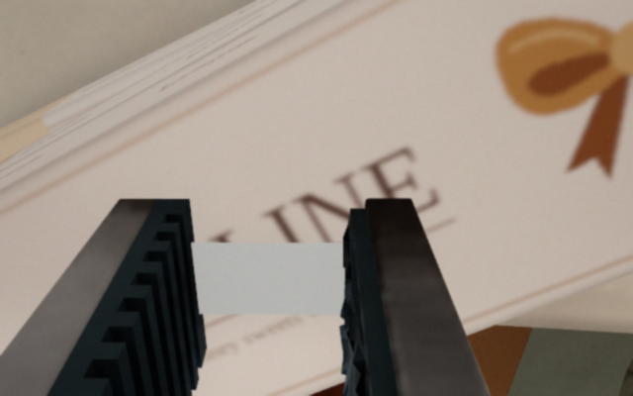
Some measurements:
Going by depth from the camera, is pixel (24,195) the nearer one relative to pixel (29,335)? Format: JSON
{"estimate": false}

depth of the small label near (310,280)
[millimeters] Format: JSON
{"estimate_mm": 72}

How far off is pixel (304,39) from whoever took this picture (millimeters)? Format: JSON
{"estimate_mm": 64}

